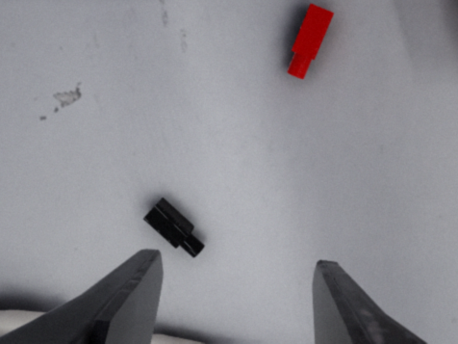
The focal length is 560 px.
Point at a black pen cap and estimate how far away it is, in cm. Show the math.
Position in the image: (168, 227)
Opposite edges: (153, 208), (200, 251)
Size in pixels = √((200 - 153)² + (251 - 208)²) = 64 px
Actual size ≈ 3.3 cm
Distance from the camera = focal length · actual size / size in pixels = 560 · 3.3 / 64 = 28.9 cm
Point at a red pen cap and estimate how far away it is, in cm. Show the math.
Position in the image: (300, 60)
Opposite edges: (293, 75), (322, 8)
Size in pixels = √((322 - 293)² + (75 - 8)²) = 73 px
Actual size ≈ 3.3 cm
Distance from the camera = focal length · actual size / size in pixels = 560 · 3.3 / 73 = 25.3 cm
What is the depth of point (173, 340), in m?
0.303
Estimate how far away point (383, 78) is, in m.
0.276
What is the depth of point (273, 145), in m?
0.288
